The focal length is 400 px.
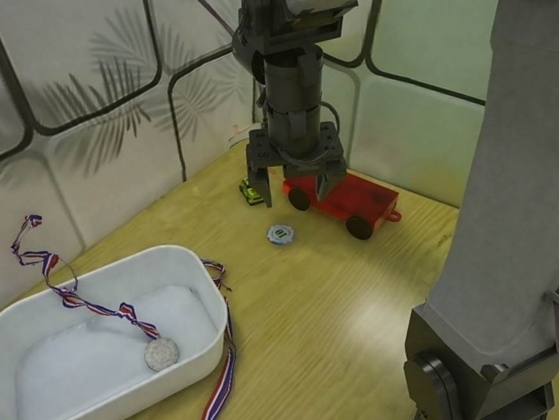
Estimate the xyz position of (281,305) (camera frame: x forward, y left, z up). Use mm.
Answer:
(487, 1, -116)

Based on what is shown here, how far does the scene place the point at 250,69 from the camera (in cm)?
42.4

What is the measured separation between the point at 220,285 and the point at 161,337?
10.1 centimetres

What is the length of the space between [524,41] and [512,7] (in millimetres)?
14

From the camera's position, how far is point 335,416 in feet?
1.29

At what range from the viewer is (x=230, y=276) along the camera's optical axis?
0.52m

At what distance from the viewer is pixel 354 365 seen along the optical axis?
432 mm

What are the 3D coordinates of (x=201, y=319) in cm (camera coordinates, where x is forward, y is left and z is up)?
(46.8, 9.6, -13.2)

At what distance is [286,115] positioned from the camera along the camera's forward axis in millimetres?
404

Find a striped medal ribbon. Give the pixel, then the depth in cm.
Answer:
(228, 370), 41.9 cm

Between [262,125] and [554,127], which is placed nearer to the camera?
[554,127]

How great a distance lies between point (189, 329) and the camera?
45.7 cm

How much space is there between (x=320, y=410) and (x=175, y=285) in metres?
0.23

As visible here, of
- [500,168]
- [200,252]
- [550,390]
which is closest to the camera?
[500,168]

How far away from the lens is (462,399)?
0.27 m

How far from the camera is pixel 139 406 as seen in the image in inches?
14.80

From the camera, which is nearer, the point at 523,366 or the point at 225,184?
the point at 523,366

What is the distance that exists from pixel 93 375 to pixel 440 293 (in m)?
0.36
